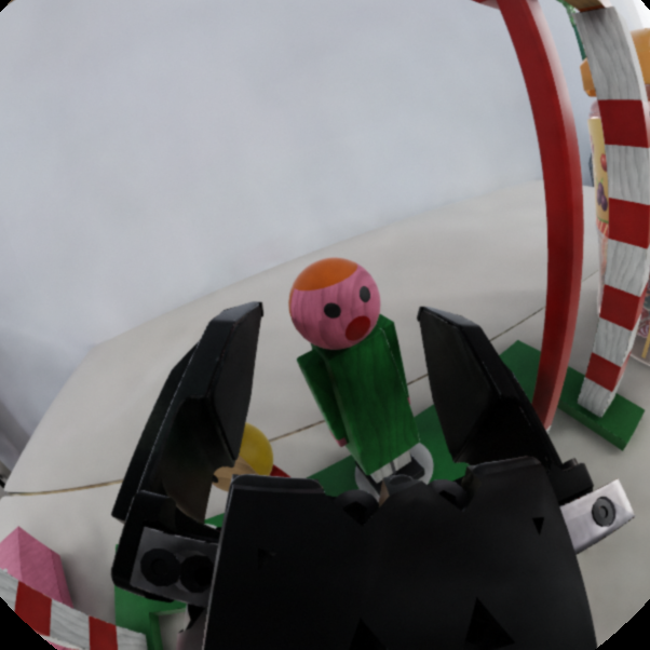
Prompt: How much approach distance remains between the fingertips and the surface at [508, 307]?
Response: approx. 11.9cm

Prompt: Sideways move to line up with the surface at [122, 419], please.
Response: left: 23.5cm

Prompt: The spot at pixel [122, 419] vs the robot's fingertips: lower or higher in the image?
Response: lower

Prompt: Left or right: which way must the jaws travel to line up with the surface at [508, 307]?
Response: right

